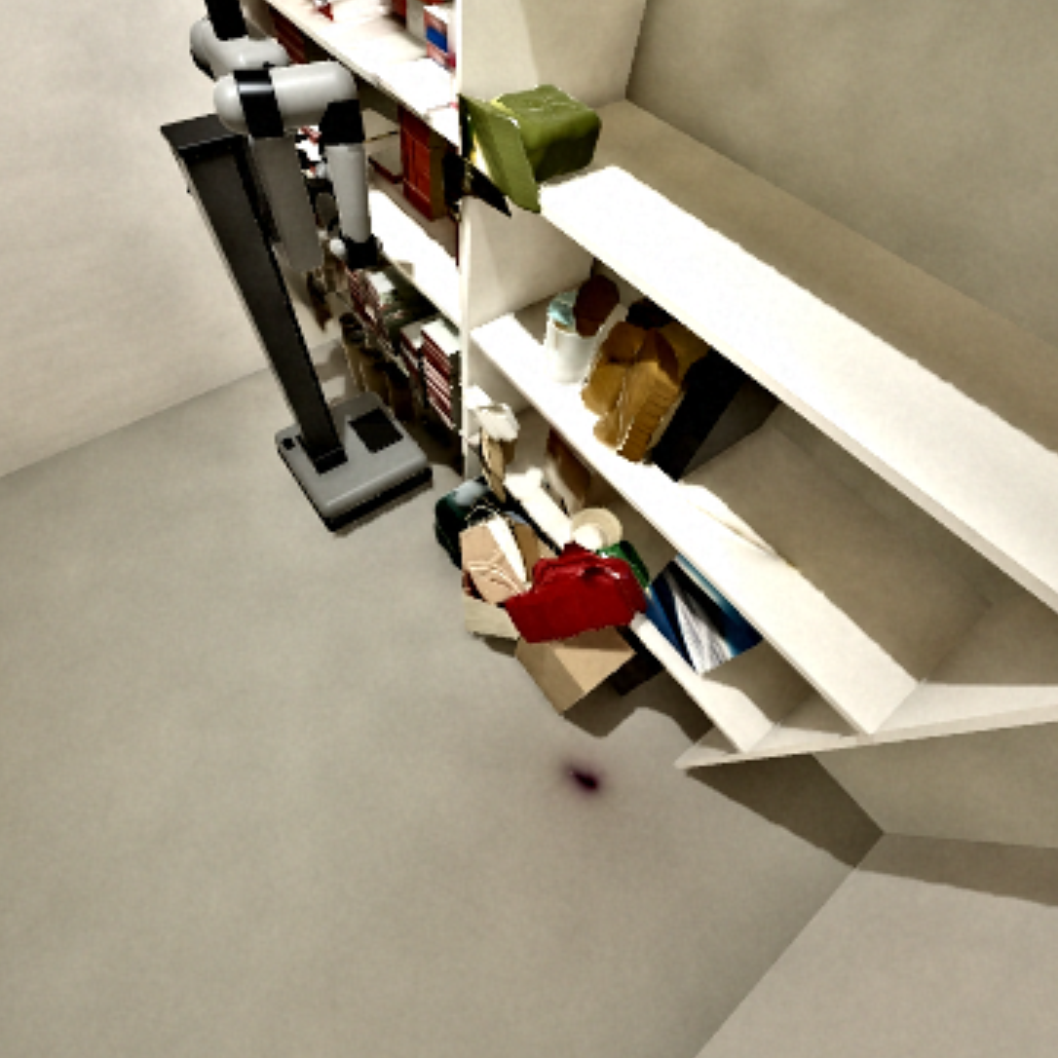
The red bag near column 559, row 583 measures 22 centimeters across.
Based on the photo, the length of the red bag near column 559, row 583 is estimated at 35 centimeters.
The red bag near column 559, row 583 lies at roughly 123 centimeters from the camera.
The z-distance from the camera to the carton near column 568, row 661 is 133 centimeters.
